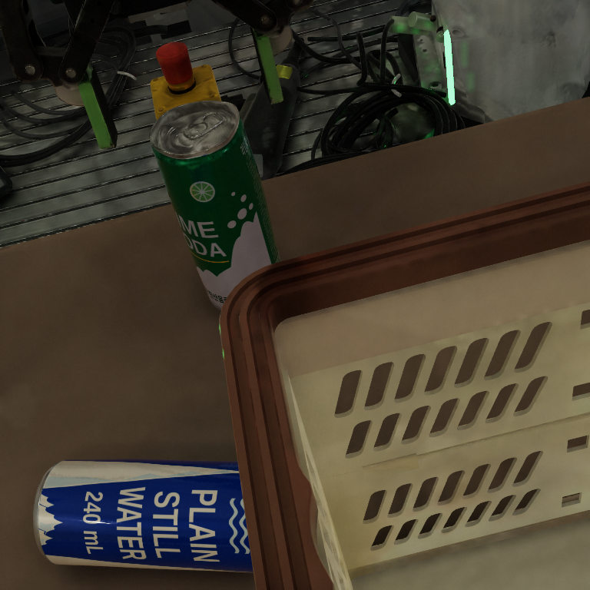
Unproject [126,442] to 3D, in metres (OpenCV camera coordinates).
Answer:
(-0.098, 0.086, 0.471)

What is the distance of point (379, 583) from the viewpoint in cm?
38.1

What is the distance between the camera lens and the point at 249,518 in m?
0.19

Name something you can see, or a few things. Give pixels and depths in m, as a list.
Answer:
- cream basket [423,279]: 0.241 m
- green can [238,243]: 0.470 m

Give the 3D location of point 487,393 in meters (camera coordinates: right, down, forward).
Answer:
(0.071, 0.037, 0.299)

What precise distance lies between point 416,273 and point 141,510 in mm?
208

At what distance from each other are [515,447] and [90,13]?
27.5 cm

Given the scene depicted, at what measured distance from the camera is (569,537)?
38.0 centimetres

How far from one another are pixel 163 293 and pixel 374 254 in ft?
1.08

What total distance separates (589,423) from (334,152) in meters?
0.54

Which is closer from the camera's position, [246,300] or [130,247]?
[246,300]

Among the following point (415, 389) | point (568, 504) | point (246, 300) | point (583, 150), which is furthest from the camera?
point (583, 150)

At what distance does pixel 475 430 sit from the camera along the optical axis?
1.031ft

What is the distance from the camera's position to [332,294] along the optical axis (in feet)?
0.79

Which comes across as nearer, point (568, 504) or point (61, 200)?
point (568, 504)

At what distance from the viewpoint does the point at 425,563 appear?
383 mm

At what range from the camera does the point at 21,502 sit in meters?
0.46

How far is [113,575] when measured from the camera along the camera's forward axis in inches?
16.36
